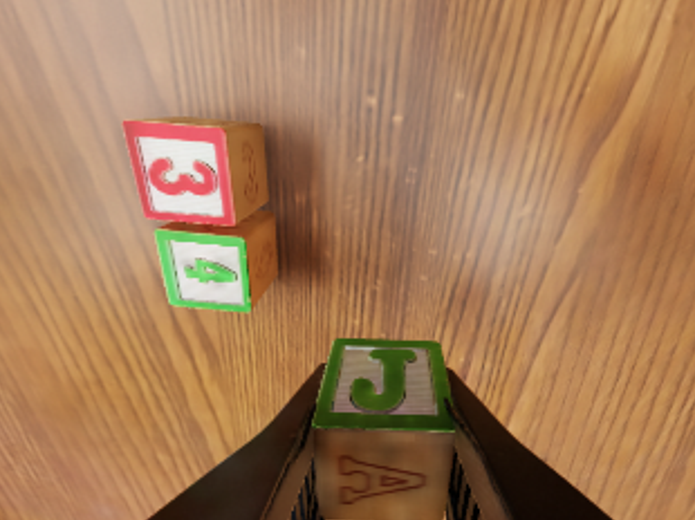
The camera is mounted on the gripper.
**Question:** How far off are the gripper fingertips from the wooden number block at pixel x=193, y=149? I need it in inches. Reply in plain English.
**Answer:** The straight-line distance between the gripper tips and the wooden number block at pixel x=193, y=149 is 3.5 inches.

